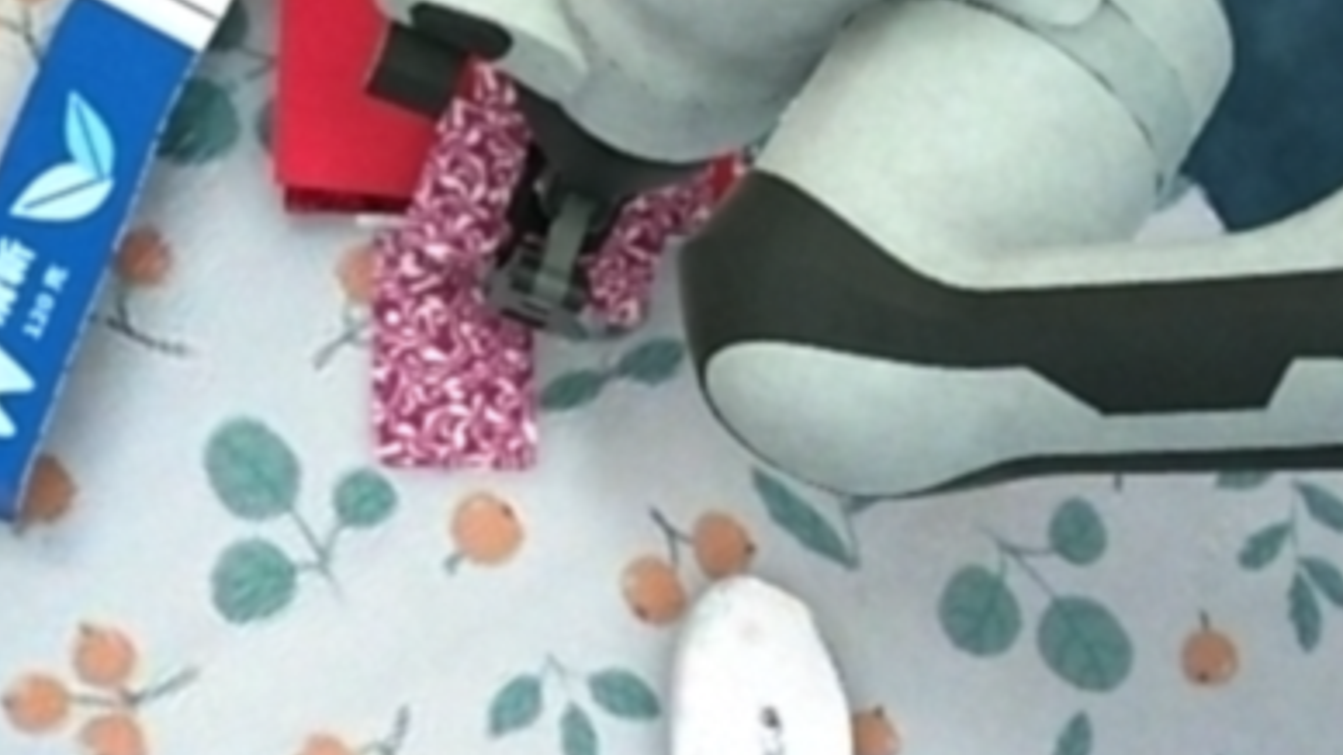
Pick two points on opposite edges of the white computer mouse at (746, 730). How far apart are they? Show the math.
Real size: about 6.0 cm
Edges: (672, 730), (851, 730)
Size in the image = 851 - 672 = 179 px
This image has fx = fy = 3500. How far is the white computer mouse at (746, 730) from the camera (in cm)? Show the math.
Depth = focal length * real size / size in the image = 3500 * 6.0 / 179 = 117.3 cm
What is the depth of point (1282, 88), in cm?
130.8
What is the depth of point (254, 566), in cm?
119.0
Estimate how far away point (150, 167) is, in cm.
122.9
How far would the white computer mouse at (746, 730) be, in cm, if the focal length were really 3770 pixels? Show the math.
Depth = focal length * real size / size in the image = 3770 * 6.0 / 179 = 126.4 cm
